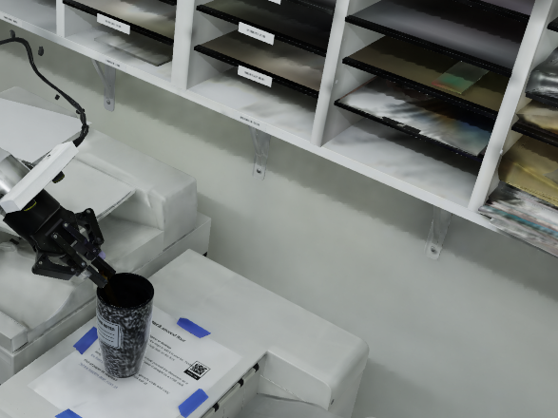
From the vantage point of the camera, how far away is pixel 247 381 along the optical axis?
4.668ft

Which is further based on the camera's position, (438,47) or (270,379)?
(270,379)

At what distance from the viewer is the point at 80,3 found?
1366 millimetres

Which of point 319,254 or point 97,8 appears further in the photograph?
point 319,254

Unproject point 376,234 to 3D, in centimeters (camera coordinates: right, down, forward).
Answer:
(18.6, 4.8, 160.9)

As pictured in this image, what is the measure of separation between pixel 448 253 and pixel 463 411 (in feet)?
1.149

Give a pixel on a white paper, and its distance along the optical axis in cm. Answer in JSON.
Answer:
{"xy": [83, 380], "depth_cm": 130.3}

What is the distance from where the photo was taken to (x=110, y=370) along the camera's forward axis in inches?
51.49

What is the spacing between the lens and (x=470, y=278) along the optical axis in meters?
1.537

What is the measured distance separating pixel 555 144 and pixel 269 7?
1.602 feet

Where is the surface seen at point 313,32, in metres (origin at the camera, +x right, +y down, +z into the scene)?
(0.049, -0.254, 1.212)

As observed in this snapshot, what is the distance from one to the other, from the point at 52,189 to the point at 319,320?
540 millimetres

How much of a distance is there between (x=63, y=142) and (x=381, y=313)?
0.714 meters

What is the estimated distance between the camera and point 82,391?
1.284 meters

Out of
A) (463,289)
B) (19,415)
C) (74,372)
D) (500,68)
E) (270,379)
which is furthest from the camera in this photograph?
(463,289)

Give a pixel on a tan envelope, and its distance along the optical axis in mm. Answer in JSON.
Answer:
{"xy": [522, 163], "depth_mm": 1076}

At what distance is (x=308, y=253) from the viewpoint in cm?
172.2

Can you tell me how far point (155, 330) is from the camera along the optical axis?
55.98 inches

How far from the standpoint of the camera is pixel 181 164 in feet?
5.968
